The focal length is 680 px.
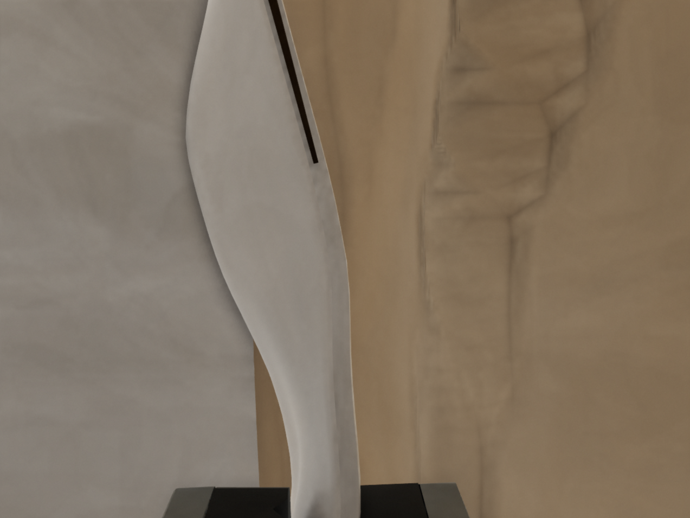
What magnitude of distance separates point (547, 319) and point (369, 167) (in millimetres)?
59

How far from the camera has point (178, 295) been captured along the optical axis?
13.0 cm

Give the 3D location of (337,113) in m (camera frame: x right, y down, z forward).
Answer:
(-0.002, -0.035, 0.163)

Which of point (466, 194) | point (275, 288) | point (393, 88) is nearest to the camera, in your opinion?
point (275, 288)

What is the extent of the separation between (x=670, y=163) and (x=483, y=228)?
33 millimetres

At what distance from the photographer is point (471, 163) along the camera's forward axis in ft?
0.377

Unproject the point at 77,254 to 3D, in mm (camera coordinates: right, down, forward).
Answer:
(-51, -1, 130)

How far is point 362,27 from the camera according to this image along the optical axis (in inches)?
5.89

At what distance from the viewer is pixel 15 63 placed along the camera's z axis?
0.122m

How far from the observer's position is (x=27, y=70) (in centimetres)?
12.3

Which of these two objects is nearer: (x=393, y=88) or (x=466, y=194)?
(x=466, y=194)

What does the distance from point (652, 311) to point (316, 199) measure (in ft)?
0.194

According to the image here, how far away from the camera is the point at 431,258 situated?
12.2 centimetres

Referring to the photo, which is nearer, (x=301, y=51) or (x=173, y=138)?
(x=173, y=138)

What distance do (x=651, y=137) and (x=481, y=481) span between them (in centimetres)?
7.4

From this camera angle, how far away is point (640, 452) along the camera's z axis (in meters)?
0.112

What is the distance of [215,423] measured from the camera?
0.140 meters

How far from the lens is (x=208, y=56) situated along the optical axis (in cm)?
10.4

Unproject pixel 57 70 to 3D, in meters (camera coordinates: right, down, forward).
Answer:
(-0.052, -0.034, 0.123)

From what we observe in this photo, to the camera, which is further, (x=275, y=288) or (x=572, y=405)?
(x=572, y=405)

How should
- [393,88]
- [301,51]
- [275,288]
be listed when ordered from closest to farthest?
1. [275,288]
2. [393,88]
3. [301,51]

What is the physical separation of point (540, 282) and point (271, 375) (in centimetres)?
5.1
